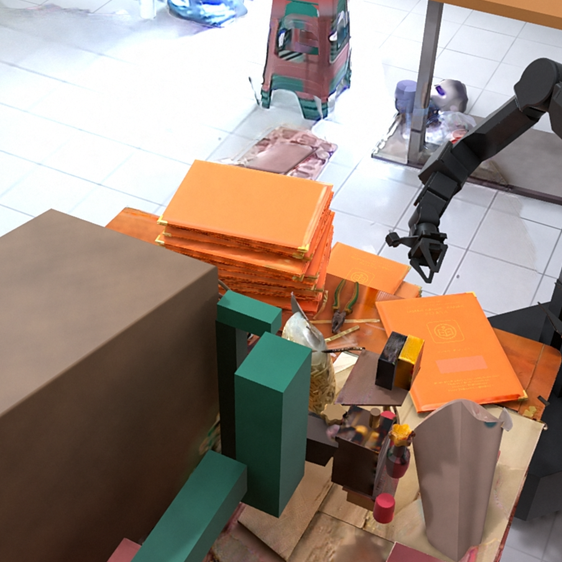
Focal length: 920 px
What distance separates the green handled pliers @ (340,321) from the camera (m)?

2.09 meters

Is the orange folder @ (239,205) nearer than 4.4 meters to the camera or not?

yes

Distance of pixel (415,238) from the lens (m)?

2.22 meters

